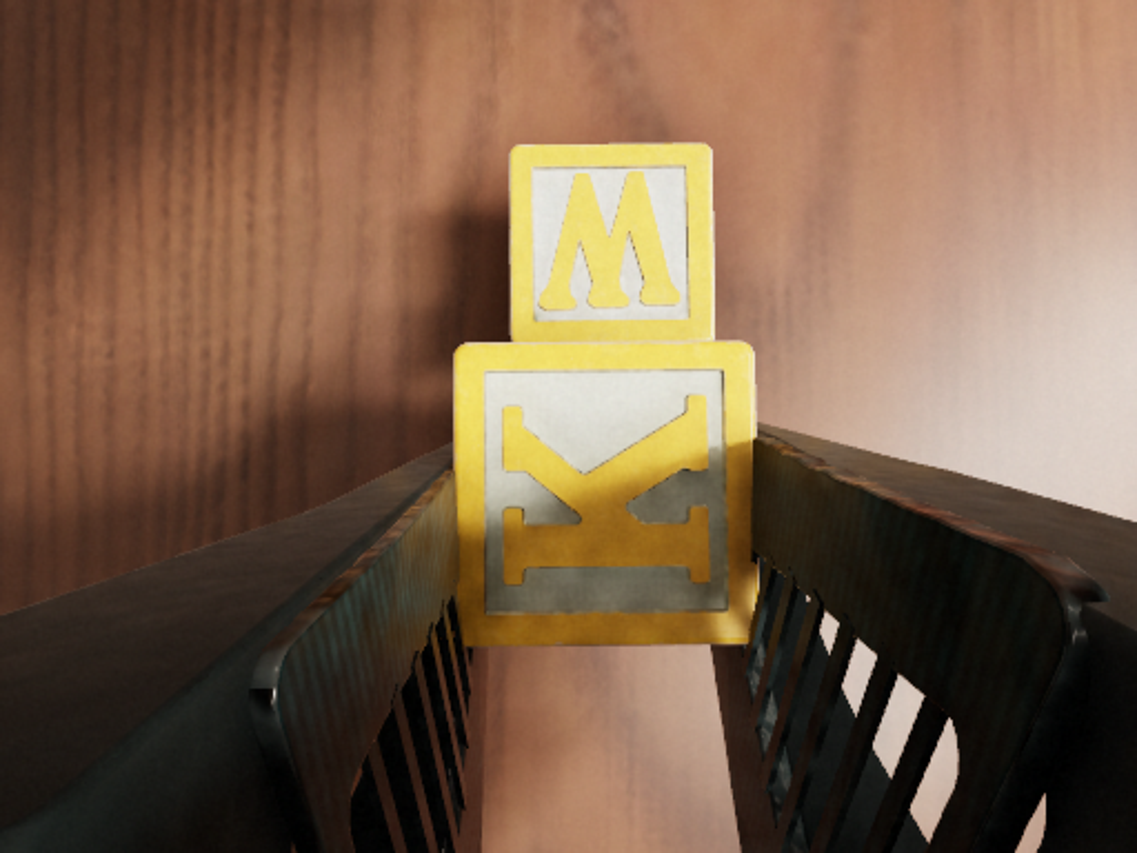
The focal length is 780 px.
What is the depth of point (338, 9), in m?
0.144
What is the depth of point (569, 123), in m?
0.144
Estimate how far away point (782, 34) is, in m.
0.145
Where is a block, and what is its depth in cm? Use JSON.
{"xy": [638, 438], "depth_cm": 7.6}
